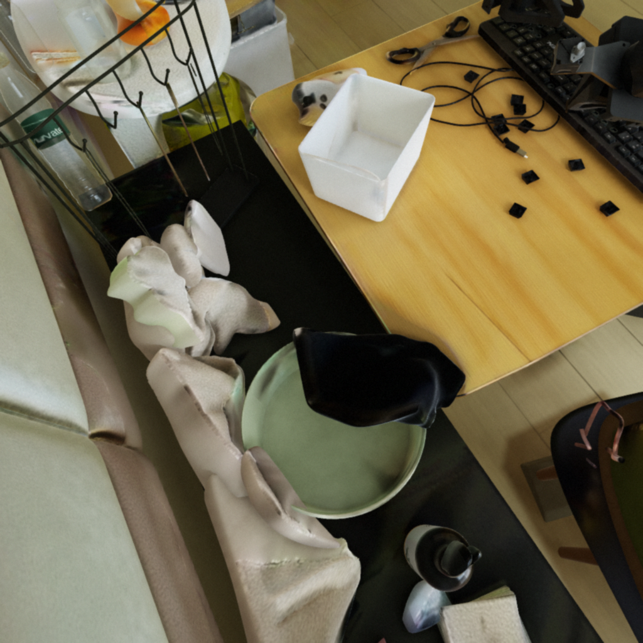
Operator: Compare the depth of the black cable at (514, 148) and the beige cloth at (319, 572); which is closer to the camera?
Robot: beige cloth
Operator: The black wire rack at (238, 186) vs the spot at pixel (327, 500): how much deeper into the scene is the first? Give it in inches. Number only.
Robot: 7.8
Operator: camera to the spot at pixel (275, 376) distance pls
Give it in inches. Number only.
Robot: 23.3
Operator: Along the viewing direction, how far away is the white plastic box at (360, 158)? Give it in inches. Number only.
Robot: 26.2
